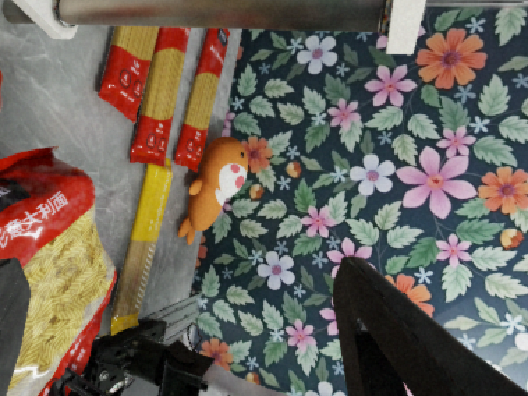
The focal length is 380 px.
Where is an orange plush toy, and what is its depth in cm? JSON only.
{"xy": [224, 166], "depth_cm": 74.8}
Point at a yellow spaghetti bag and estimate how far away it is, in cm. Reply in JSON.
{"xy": [149, 211], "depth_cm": 62.6}
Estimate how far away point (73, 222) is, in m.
0.287
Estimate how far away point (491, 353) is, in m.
0.719
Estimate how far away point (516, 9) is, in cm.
72.5
